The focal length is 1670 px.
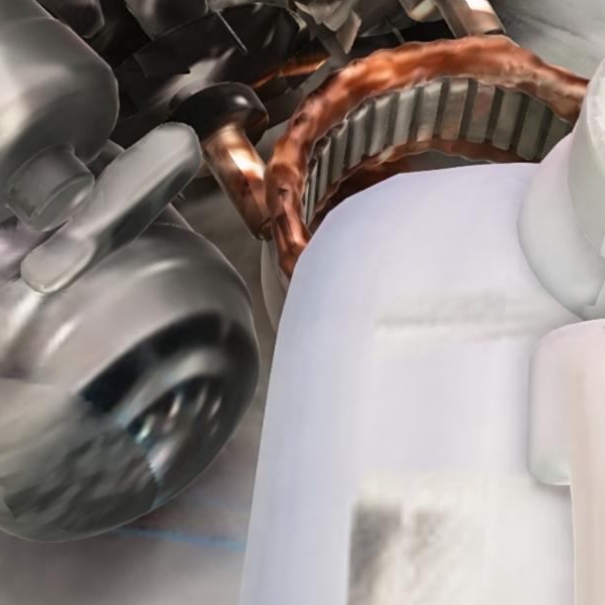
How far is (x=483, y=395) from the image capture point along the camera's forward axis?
10.88 inches

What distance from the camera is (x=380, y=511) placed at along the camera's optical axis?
0.273 m

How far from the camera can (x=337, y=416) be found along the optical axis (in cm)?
28.7

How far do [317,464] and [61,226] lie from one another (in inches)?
6.94

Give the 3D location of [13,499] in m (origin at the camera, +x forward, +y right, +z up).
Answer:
(0.441, -0.077, -0.052)

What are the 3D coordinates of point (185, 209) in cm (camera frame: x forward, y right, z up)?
(56.3, -3.9, 3.1)

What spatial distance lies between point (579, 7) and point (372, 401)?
0.363 meters

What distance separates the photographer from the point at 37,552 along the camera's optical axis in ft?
1.632

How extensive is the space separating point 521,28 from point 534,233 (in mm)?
335

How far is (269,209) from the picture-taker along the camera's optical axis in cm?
49.9

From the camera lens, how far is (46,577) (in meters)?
0.494

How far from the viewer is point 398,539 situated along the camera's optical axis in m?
0.269

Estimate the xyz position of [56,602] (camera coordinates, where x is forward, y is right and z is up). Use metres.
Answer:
(0.490, -0.072, -0.088)

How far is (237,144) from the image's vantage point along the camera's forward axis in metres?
0.511

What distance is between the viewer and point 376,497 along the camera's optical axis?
0.901 ft
